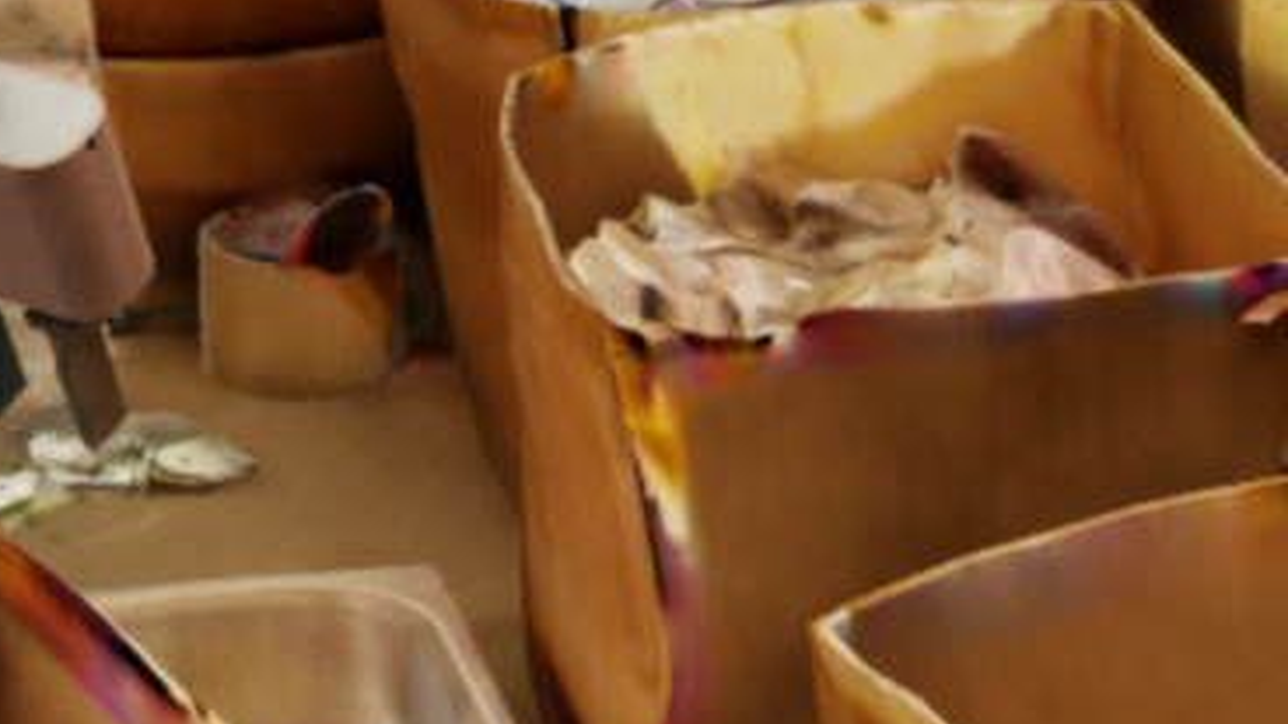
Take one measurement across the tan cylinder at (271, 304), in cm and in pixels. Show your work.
Physical size: about 8.4 cm
Opposite edges: (200, 304), (402, 304)
Apparent size = 402 - 200 = 202 px
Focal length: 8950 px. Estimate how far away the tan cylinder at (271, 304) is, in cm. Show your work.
Distance from the camera = focal length * physical size / apparent size = 8950 * 8.4 / 202 = 372.2 cm
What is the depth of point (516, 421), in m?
3.53
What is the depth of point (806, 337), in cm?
307.4
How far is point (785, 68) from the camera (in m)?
3.39
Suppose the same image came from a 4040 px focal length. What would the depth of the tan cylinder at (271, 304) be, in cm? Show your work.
Distance from the camera = focal length * physical size / apparent size = 4040 * 8.4 / 202 = 168.0 cm
